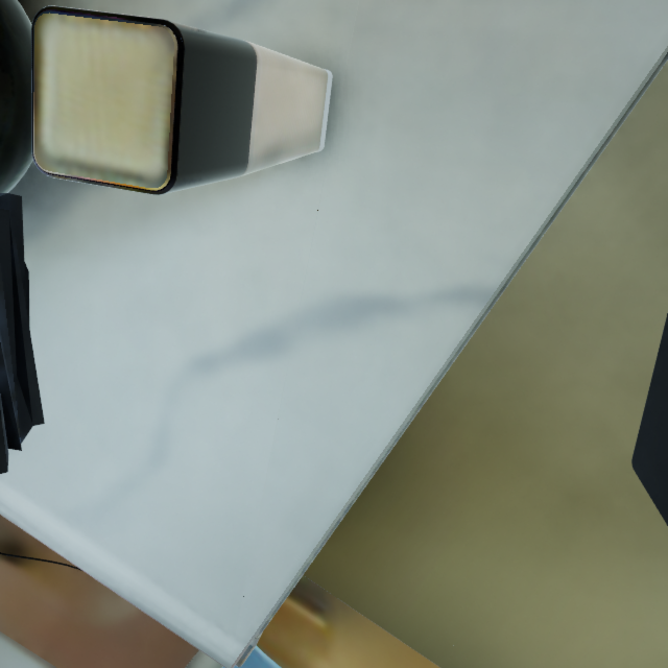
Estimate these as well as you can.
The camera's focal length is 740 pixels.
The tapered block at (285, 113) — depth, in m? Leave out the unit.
0.197
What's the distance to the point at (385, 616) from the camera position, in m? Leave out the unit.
1.184
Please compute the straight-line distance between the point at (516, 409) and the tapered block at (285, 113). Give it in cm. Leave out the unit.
89.7
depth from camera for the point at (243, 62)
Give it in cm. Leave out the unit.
15.9
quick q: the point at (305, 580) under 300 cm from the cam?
yes
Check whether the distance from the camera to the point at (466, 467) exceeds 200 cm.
no
